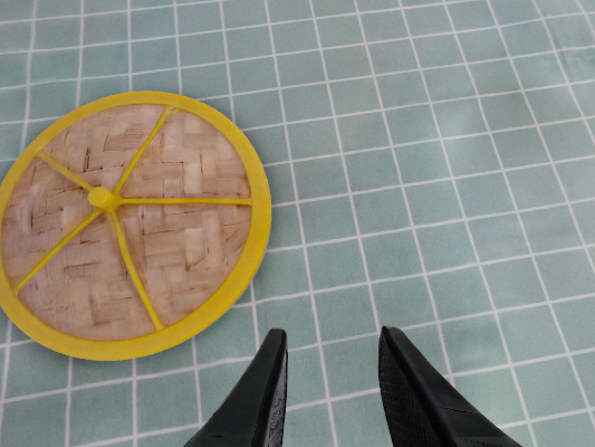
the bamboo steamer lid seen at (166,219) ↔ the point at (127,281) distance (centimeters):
5.0
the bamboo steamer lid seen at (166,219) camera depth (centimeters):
20.0
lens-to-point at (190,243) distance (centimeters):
20.0
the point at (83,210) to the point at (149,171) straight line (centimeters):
5.2
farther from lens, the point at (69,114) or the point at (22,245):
point at (69,114)
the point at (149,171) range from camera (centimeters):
20.8
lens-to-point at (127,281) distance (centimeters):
19.4
